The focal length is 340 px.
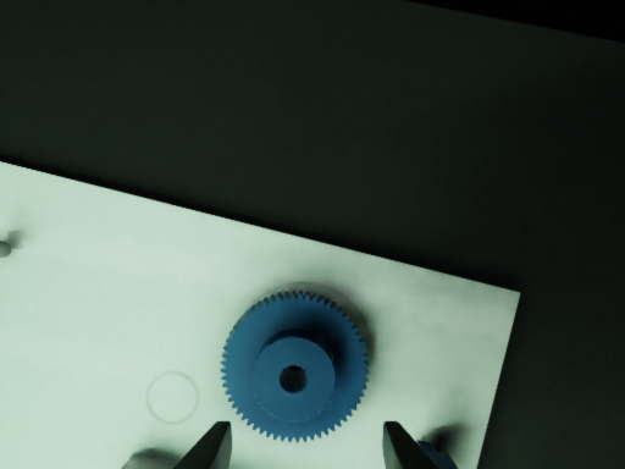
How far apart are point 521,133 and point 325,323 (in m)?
0.127

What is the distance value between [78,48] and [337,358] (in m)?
0.184

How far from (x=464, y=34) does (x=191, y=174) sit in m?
0.144

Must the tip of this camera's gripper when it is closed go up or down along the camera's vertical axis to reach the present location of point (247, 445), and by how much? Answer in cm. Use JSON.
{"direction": "down", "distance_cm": 3.3}

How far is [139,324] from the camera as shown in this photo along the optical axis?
15.2 centimetres

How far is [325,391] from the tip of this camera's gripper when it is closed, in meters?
0.029

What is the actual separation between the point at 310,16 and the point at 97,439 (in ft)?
0.710

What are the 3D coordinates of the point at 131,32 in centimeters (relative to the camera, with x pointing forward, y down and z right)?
(15.9, -9.5, -8.5)

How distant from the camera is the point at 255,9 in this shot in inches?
6.27

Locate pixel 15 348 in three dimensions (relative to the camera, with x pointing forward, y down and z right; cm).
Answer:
(15.2, 5.1, -13.3)

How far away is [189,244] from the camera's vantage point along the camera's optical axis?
6.00 inches

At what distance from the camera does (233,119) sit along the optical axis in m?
0.159

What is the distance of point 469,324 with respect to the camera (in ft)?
0.501

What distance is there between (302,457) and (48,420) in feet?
0.377

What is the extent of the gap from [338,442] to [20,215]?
0.576 feet

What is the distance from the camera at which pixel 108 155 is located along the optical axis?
0.522 ft

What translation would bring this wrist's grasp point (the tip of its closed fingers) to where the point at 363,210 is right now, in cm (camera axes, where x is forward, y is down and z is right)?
(5.6, -7.2, 2.5)

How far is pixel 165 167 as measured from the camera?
0.522 ft

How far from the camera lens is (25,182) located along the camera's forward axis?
15.2 centimetres

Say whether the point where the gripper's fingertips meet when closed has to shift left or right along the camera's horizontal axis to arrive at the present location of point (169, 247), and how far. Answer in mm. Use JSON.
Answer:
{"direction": "left", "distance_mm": 63}

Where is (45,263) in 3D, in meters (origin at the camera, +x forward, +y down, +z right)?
(0.152, 0.013, -0.119)

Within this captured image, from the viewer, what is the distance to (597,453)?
0.160 metres
